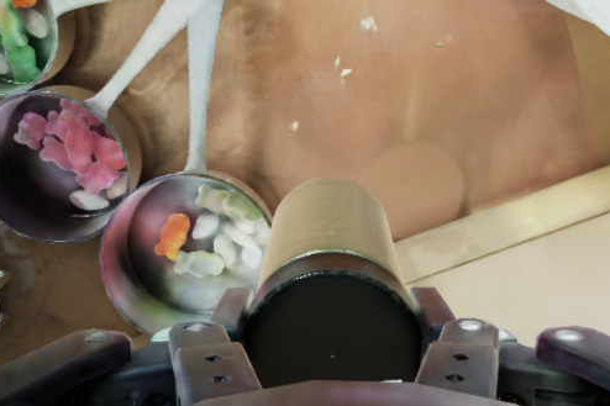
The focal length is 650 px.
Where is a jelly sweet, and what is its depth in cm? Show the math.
Location: (195, 259)
Endpoints: (176, 263), (224, 263)
Size in the image = 224 - 176 = 48 px
Physical size ≈ 2.5 cm
Depth = focal length · physical size / size in the image = 650 · 2.5 / 48 = 33.9 cm
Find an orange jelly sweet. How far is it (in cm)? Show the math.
Location: (173, 237)
Endpoints: (166, 255), (181, 213)
Size in the image = √((181 - 166)² + (255 - 213)²) = 45 px
Physical size ≈ 2.3 cm
Depth = focal length · physical size / size in the image = 650 · 2.3 / 45 = 33.2 cm
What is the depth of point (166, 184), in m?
0.336
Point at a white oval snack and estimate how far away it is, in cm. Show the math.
Location: (230, 257)
Endpoints: (216, 236), (235, 261)
Size in the image = √((235 - 216)² + (261 - 236)²) = 31 px
Physical size ≈ 1.7 cm
Depth = focal length · physical size / size in the image = 650 · 1.7 / 31 = 35.6 cm
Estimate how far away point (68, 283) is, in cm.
35.7
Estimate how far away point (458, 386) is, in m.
0.094
